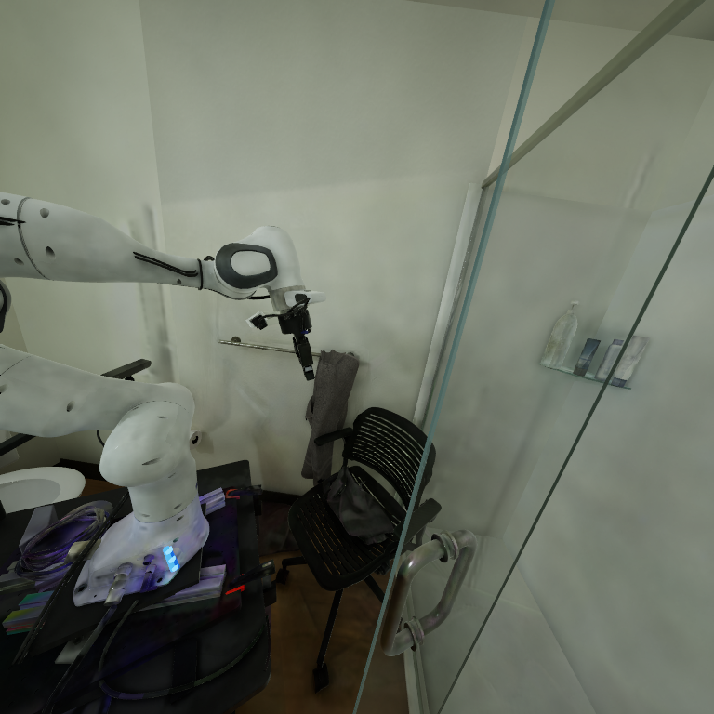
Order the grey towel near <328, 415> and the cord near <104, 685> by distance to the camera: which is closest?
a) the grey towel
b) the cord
b) the cord

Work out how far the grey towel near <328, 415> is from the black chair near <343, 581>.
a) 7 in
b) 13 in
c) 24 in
c) 24 in

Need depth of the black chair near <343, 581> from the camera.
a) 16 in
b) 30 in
b) 30 in

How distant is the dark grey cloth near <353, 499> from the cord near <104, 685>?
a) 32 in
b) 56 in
a) 32 in

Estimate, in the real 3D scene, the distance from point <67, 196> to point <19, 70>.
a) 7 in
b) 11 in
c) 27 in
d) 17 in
d) 17 in

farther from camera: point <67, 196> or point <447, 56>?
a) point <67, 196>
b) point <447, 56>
a) point <67, 196>

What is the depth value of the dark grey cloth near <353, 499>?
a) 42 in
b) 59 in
a) 42 in

